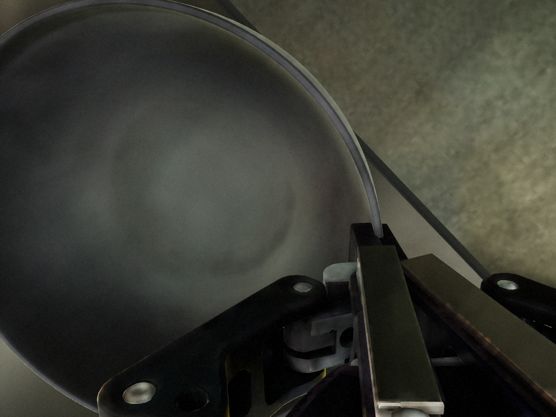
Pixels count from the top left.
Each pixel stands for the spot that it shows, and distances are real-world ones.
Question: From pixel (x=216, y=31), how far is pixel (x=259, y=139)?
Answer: Around 0.059 meters, point to point.

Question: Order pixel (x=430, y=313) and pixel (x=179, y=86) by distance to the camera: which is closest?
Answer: Pixel (x=430, y=313), by the look of it.

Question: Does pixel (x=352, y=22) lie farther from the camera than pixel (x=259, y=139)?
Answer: Yes

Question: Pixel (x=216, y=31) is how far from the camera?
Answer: Estimated at 0.172 meters.

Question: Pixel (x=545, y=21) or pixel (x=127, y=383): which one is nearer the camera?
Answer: Pixel (x=127, y=383) is the nearer one.

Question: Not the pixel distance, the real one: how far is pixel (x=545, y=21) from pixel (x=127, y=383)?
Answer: That's roughly 0.962 meters.

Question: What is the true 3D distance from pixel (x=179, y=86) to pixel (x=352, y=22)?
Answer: About 0.758 meters.

